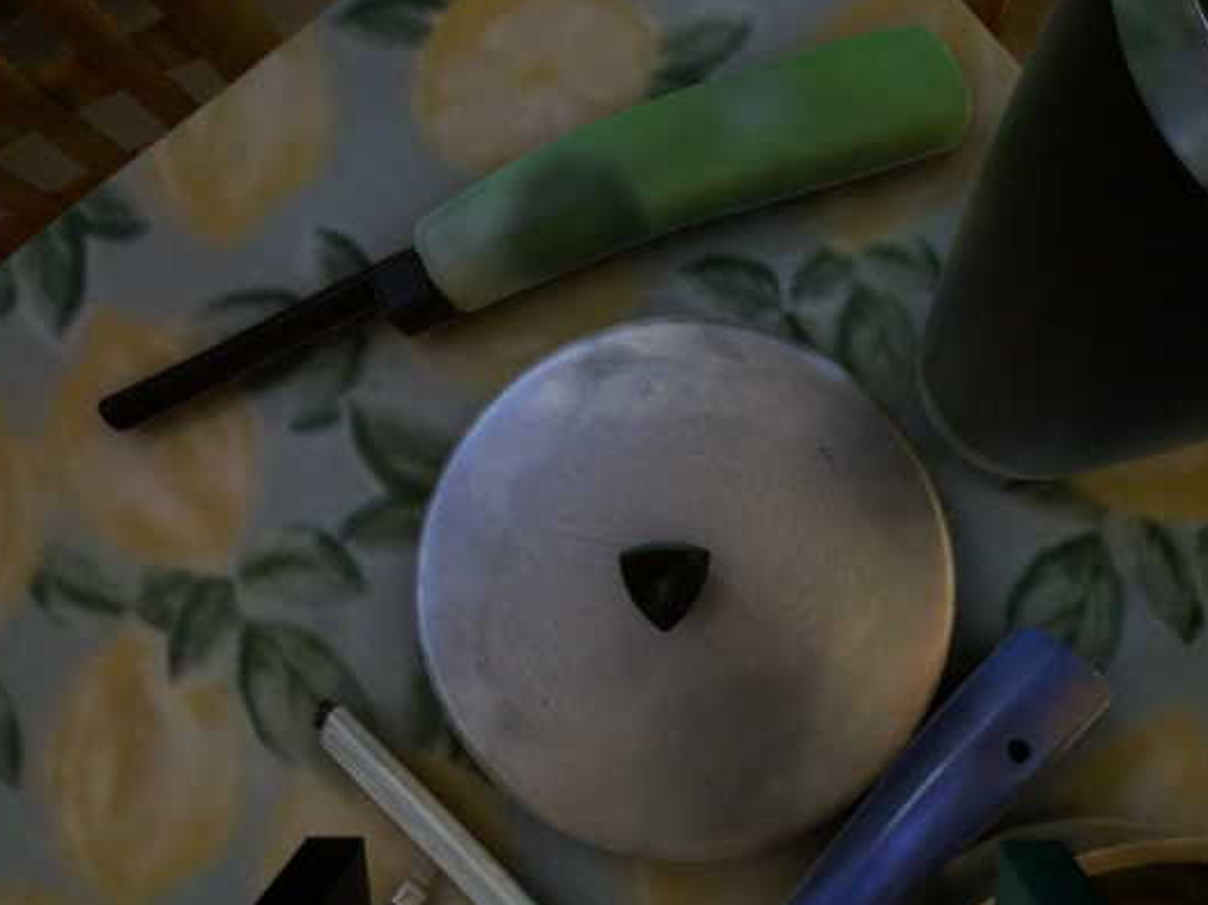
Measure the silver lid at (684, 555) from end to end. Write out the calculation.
True span ~ 15.5 cm
Opposite edges: (684, 315), (684, 861)
Apparent span = 861 - 315 = 546 px
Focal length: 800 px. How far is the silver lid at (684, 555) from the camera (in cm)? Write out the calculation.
Distance = focal length * true span / apparent span = 800 * 15.5 / 546 = 22.7 cm
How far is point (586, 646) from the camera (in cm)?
22.5
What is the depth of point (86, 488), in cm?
26.3
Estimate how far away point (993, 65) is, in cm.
25.7
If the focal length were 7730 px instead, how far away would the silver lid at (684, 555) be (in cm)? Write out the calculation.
Distance = focal length * true span / apparent span = 7730 * 15.5 / 546 = 219.4 cm
